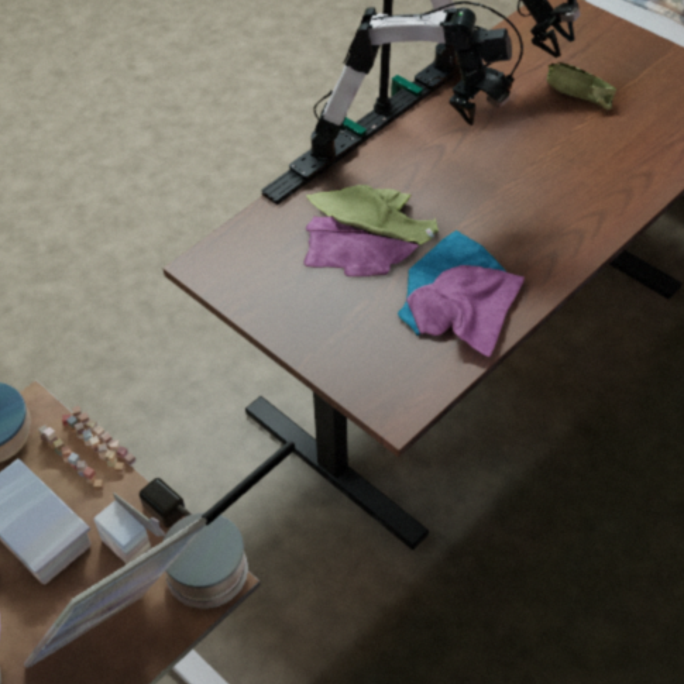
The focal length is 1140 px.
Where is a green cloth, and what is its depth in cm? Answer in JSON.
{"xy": [587, 90], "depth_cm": 317.0}
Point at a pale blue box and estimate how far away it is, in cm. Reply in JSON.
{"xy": [26, 512], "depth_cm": 237.2}
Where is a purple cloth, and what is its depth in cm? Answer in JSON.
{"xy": [492, 292], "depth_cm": 274.3}
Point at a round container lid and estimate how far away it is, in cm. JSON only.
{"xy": [10, 416], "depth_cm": 251.7}
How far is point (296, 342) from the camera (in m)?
2.710
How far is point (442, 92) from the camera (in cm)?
325.2
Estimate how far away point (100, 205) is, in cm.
411.0
